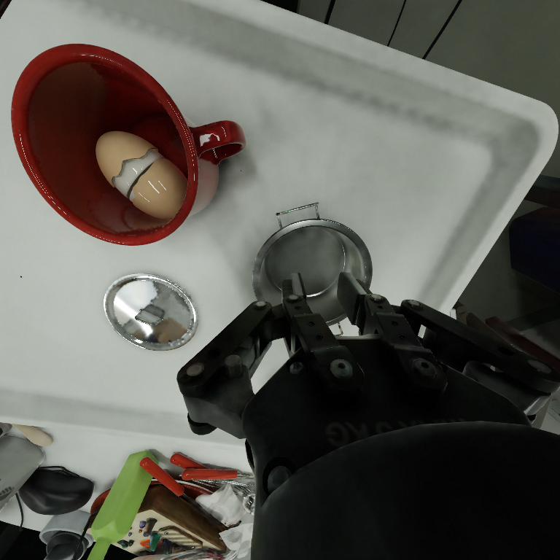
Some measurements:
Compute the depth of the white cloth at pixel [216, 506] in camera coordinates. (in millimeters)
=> 388
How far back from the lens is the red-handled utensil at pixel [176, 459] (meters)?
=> 0.353
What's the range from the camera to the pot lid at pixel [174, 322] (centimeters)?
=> 25.4
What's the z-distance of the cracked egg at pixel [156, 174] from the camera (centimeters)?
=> 15.5
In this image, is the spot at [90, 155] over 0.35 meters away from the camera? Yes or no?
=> no
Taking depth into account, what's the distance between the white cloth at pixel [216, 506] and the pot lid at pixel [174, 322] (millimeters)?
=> 370
